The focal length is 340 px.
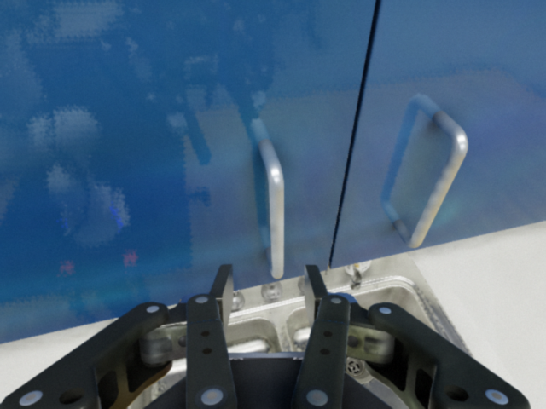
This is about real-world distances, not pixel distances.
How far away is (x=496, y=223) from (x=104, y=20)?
1.144 feet

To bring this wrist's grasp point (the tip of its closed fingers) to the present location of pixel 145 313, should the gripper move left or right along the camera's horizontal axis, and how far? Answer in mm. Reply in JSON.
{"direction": "left", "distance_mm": 46}

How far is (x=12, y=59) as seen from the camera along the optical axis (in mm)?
132

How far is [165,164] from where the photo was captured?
7.26 inches

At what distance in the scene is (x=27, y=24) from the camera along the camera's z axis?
125 millimetres

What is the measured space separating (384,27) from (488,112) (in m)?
0.104

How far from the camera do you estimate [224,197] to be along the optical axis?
8.37 inches

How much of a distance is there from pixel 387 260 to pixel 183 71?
93.2 cm

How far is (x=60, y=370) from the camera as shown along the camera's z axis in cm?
9.9

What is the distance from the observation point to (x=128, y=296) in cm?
26.4

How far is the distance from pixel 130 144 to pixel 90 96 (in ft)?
0.094

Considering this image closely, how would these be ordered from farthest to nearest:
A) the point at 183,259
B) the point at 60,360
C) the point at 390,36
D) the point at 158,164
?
the point at 183,259
the point at 158,164
the point at 390,36
the point at 60,360

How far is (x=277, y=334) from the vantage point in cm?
84.9

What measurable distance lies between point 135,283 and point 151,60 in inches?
6.69

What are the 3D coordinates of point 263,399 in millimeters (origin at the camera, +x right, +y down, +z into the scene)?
(-3, 53, 92)

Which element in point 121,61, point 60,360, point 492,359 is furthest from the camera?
point 492,359

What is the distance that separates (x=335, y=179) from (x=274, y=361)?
0.141 meters

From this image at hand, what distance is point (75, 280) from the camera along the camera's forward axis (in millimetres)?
235

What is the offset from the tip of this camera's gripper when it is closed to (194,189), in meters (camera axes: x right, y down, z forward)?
(-0.044, -0.051, 0.015)

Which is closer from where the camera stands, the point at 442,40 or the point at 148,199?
the point at 442,40

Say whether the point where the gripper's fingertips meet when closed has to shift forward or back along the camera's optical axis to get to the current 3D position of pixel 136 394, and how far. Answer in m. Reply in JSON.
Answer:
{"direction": "back", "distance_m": 0.064}

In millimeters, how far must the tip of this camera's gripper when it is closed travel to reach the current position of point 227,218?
59

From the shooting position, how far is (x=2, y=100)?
14.2cm

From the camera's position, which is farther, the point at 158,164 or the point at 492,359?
the point at 492,359

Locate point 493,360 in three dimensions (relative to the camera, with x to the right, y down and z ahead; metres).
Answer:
(0.512, 0.361, 0.793)

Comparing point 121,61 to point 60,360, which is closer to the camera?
point 60,360

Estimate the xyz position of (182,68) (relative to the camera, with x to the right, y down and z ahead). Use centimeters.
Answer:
(-4.0, -6.0, 15.0)
